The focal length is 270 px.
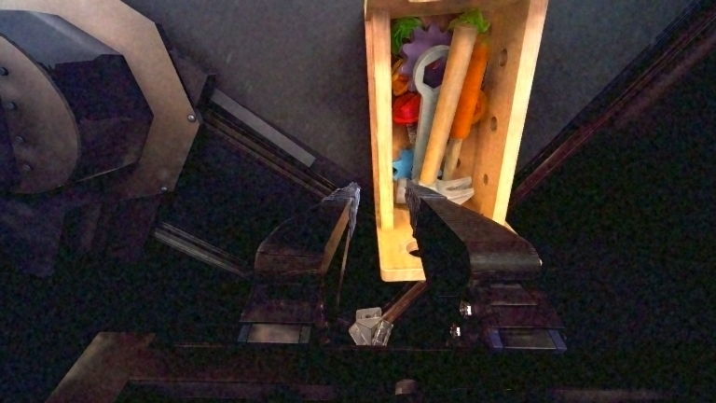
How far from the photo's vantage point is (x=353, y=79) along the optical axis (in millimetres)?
275

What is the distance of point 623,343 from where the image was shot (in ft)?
0.60

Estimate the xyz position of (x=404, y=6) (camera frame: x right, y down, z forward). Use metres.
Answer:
(0.030, -0.127, 0.178)

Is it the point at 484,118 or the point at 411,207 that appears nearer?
the point at 411,207

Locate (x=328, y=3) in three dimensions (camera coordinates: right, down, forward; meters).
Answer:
(-0.026, -0.178, 0.246)

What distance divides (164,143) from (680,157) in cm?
44.4

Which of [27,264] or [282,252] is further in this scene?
[27,264]

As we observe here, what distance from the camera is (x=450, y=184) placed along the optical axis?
0.28 m

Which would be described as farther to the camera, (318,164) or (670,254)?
(318,164)

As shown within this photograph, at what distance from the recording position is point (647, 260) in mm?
194

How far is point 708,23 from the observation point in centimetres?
23.2

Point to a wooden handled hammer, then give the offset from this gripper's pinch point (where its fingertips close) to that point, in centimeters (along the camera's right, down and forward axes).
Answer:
[462,36], offset (5.5, -9.9, 2.7)

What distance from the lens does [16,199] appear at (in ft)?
0.83

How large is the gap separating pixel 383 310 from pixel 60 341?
36.1 cm

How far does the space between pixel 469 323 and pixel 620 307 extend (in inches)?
7.61

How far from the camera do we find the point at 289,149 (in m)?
0.31

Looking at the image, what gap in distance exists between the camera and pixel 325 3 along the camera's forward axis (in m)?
0.25

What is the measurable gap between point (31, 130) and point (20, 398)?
213 mm
